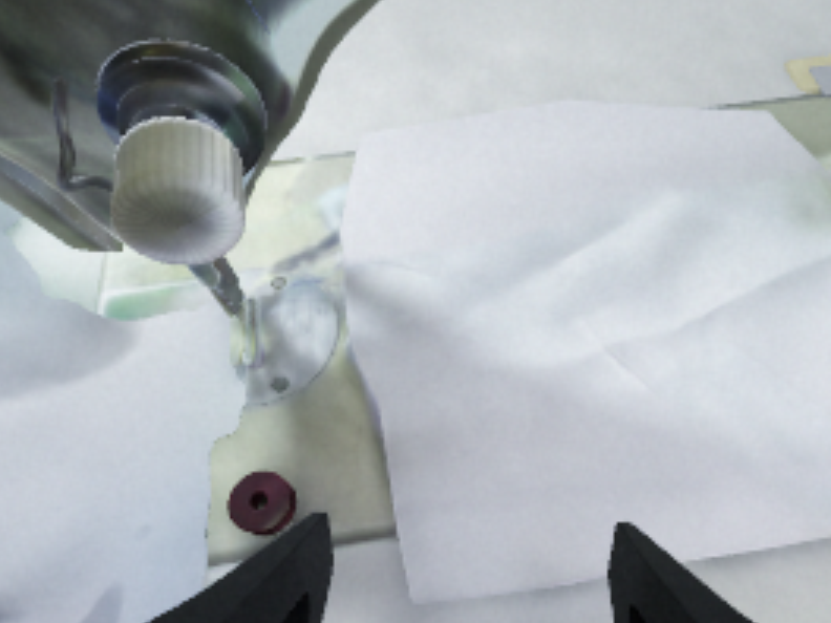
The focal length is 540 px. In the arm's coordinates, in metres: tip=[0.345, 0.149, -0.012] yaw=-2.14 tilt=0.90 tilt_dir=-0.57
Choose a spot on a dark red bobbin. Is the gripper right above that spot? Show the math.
Dark red bobbin: pixel (250, 495)
Where the gripper would land: (470, 575)
Gap right in the picture ≈ -0.075 m
Gap up in the picture ≈ 0.022 m
Picture right, in the arm's axes = (cos(yaw), sin(yaw)) = (cos(-2.14), sin(-2.14)) = (-0.539, -0.842)
Picture up, in the arm's axes = (-sin(yaw), cos(yaw)) = (0.842, -0.539)
Move = gap right · picture right + gap up · picture up = -0.075 · (-0.539, -0.842) + 0.022 · (0.842, -0.539) = (0.059, 0.051) m
New position = tip + move = (0.345, 0.149) + (0.059, 0.051) = (0.404, 0.200) m
Length of the move = √(0.059² + 0.051²) = 0.078 m
Lined up (within 0.02 m)? 0.078 ≥ 0.02, so no
